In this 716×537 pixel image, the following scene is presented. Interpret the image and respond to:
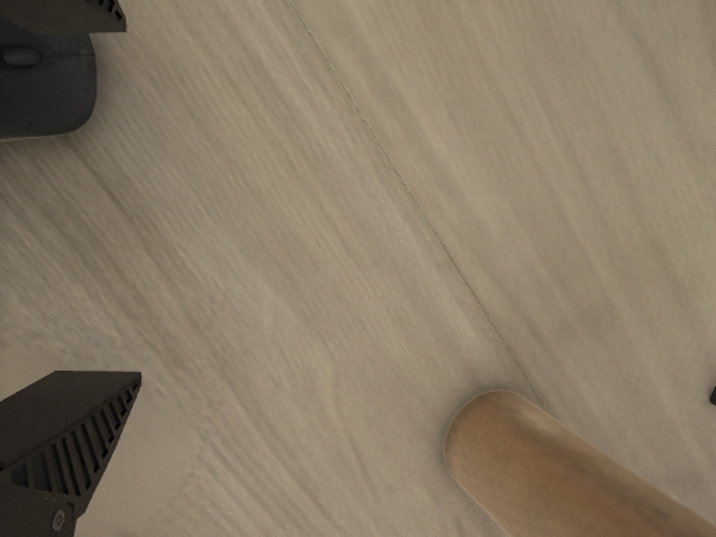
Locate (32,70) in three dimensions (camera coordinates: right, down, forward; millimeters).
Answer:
(-121, -73, 224)

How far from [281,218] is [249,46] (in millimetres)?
78

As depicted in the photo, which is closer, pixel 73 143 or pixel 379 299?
pixel 73 143

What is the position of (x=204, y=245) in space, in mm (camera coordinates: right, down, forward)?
(-70, -11, 277)

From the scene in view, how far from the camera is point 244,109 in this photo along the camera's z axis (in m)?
0.27

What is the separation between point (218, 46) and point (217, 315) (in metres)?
0.12

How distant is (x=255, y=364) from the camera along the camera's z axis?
0.30 m

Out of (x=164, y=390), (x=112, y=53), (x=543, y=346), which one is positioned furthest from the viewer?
(x=543, y=346)

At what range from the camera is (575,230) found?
0.35 m

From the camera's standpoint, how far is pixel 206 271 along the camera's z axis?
28.0 centimetres

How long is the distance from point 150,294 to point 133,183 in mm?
50

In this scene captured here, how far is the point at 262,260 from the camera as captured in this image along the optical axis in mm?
289

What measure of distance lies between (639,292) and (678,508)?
167 millimetres

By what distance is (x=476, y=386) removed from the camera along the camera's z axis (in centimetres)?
35.2

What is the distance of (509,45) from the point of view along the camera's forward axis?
312 millimetres

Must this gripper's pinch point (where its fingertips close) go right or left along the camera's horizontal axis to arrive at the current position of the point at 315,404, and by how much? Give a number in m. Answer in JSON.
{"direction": "right", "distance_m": 0.056}

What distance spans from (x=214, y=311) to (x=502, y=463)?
16.2 centimetres

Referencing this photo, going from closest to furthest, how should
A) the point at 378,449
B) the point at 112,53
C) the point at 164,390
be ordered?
the point at 112,53 < the point at 164,390 < the point at 378,449

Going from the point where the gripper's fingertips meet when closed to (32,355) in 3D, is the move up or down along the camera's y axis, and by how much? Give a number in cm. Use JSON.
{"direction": "down", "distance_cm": 5.8}

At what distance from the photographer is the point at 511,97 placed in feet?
1.05

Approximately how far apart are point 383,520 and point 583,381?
15.2cm

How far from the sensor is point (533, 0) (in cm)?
31.2

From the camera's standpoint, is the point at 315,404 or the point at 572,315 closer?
the point at 315,404

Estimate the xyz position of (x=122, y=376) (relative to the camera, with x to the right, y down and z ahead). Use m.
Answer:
(-0.070, 0.032, 0.179)

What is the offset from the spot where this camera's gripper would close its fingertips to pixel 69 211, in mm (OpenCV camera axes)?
(-43, -3, 52)

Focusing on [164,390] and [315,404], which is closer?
[164,390]

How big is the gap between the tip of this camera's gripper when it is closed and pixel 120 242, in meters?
0.07
